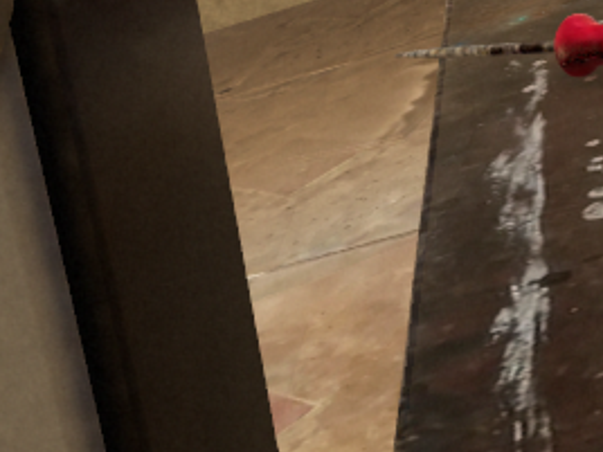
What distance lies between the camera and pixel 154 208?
25.38 inches

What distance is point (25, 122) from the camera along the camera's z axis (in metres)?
0.560

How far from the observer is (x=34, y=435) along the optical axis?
1.961ft

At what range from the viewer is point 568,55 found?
0.666 meters

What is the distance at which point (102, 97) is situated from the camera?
599mm

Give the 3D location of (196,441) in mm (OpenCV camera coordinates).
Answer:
(-40, 83, 680)

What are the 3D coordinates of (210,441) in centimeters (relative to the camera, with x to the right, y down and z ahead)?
(-3.6, 8.5, 69.6)

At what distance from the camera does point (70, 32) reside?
1.884 ft

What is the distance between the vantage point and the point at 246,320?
2.462 feet

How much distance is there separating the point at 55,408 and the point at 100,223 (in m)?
0.064

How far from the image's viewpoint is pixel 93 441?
23.76 inches

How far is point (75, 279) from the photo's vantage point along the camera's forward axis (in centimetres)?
59.9

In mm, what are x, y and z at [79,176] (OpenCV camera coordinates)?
(-74, -17, 584)
